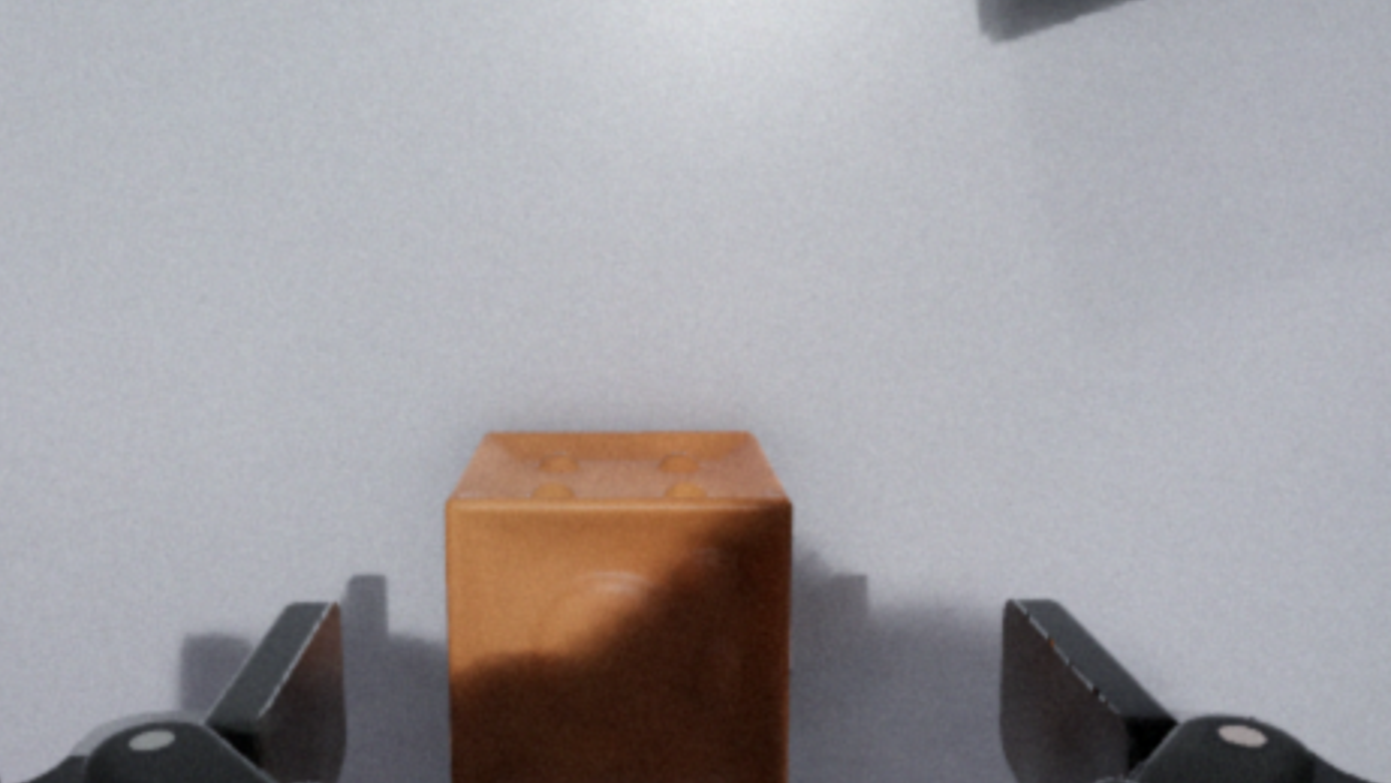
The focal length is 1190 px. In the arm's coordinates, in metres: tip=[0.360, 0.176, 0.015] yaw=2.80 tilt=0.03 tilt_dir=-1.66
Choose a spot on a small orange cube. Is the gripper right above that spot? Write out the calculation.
Small orange cube: pixel (561, 642)
Going straight down, the gripper lands at: (663, 589)
Gap right in the image ≈ -0.016 m
Gap up in the image ≈ -0.008 m
Image right, in the arm's axes = (cos(yaw), sin(yaw)) = (cos(2.80), sin(2.80)) = (-0.942, 0.335)
Image up, in the arm's axes = (-sin(yaw), cos(yaw)) = (-0.335, -0.942)
Move = gap right × image right + gap up × image up = -0.016 × (-0.942, 0.335) + (-0.008) × (-0.335, -0.942) = (0.018, 0.002) m
Goal = tip + move = (0.360, 0.176) + (0.018, 0.002) = (0.378, 0.178) m
Length of the move = √(0.018² + 0.002²) = 0.018 m
Lined up (within 0.02 m)? 0.018 < 0.02, so yes
